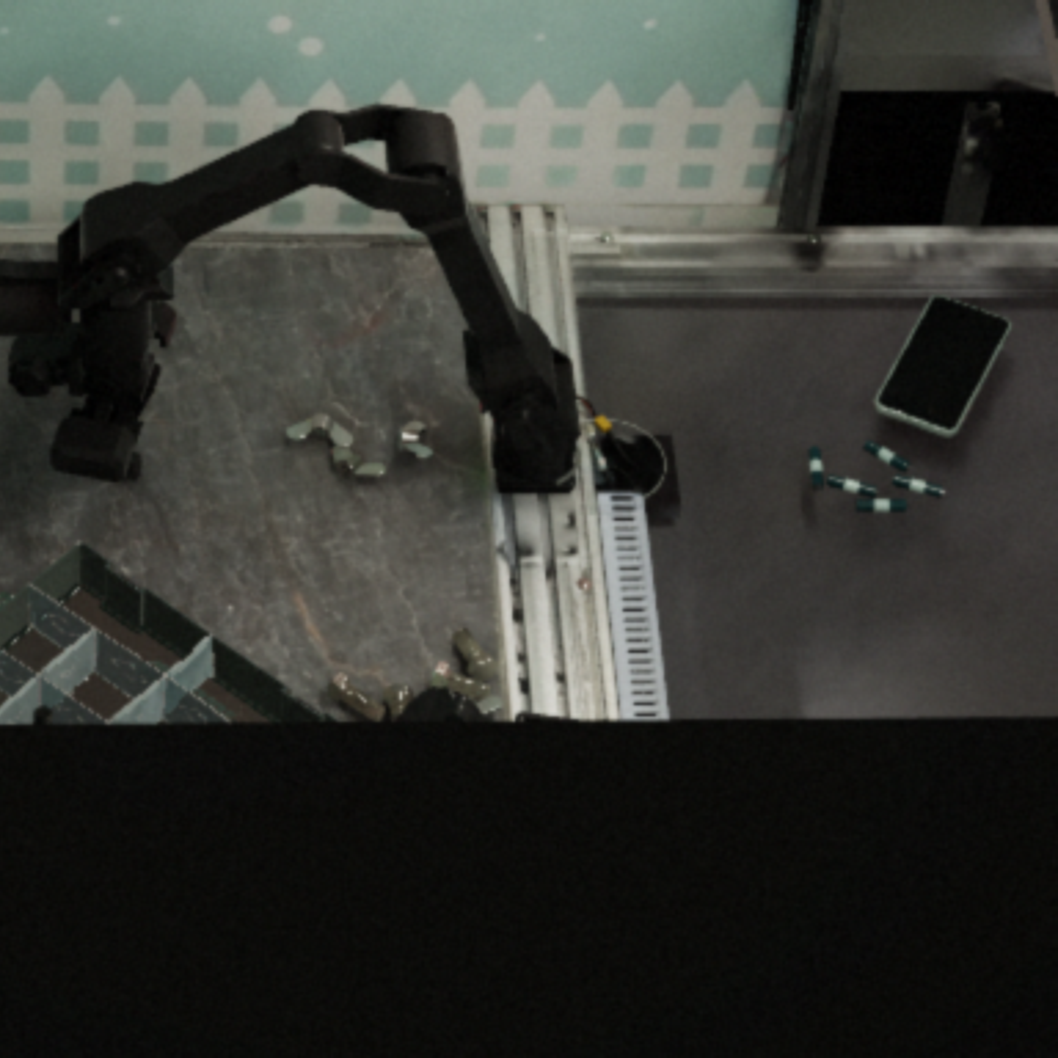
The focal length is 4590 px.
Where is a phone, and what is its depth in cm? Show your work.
Position in the image: (957, 345)
Endpoints: (903, 344), (981, 385)
Size in the image = √((981 − 903)² + (385 − 344)²) = 88 px
Physical size ≈ 7.7 cm
Depth = focal length × physical size / size in the image = 4590 × 7.7 / 88 = 401.6 cm
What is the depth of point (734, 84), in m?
3.969
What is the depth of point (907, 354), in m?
3.956
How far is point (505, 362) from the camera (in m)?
3.721
